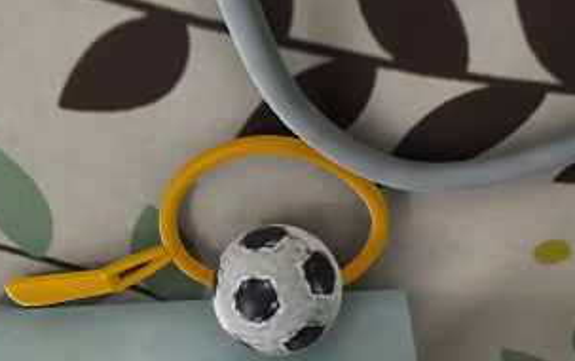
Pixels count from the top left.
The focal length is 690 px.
Query: Now determine: the spot at (133, 75) or the orange ring seen at (59, 289), which is farther from the camera? Format: JSON
Result: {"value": "orange ring seen at (59, 289)"}
Query: How far is the spot at (35, 84) from where the picture was taken (millimetres)? Format: JSON
Result: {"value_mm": 162}
Query: the camera and the spot at (48, 282) less than 100 mm apart? Format: JSON
Result: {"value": false}
Query: Checking: how far is the spot at (190, 48) from my camera right now (millimetres)? Format: JSON
Result: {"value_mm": 156}
Query: The spot at (50, 192) is how far from the camera (millimetres)? Format: JSON
Result: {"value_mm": 183}
Query: Could you estimate how much farther the spot at (124, 318) is from the camera than the spot at (126, 14) (millimetres)? Format: JSON
Result: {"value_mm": 55}
Query: What is the true 3D distance from the orange ring seen at (59, 289) to the spot at (133, 75) (millimetres)? Format: JSON
Result: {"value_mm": 72}
